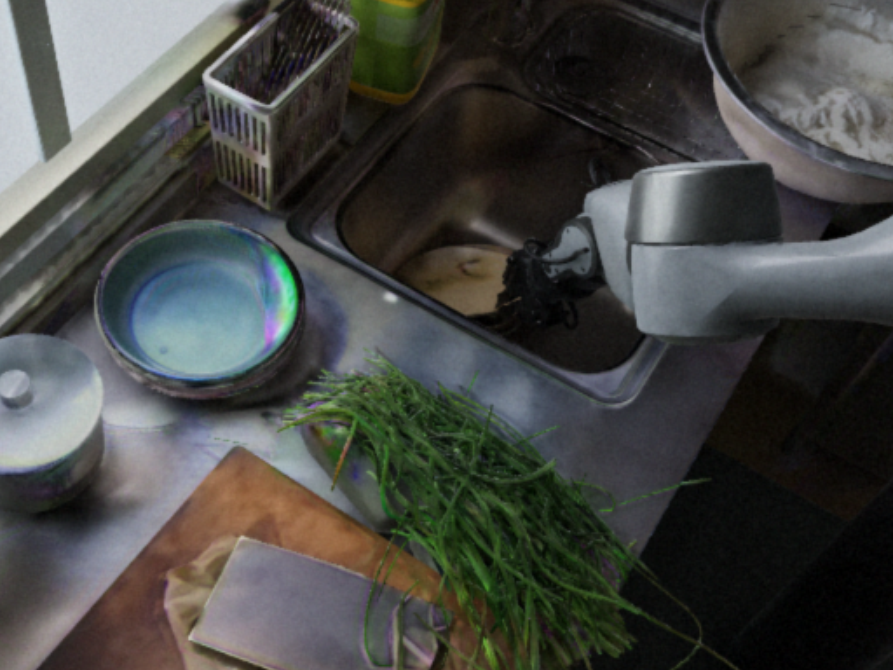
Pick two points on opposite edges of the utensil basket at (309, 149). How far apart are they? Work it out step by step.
Real size ≈ 21.1 cm
Opposite edges: (216, 164), (357, 19)
Size in pixels = √((357 - 216)² + (164 - 19)²) = 202 px
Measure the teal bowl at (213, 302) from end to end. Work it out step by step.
Real size ≈ 19.6 cm
Opposite edges: (95, 301), (299, 301)
Size in pixels = 299 - 95 = 204 px
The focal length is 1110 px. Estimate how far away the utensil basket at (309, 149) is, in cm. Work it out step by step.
Depth = focal length × real size / size in pixels = 1110 × 21.1 / 202 = 115.9 cm
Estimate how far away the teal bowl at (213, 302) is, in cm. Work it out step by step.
Depth = focal length × real size / size in pixels = 1110 × 19.6 / 204 = 106.6 cm
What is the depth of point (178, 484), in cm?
102.4
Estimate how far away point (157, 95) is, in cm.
111.0
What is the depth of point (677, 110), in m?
1.482
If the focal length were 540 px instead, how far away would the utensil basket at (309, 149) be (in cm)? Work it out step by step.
Depth = focal length × real size / size in pixels = 540 × 21.1 / 202 = 56.4 cm
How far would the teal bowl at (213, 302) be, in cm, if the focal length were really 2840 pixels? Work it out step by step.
Depth = focal length × real size / size in pixels = 2840 × 19.6 / 204 = 272.9 cm
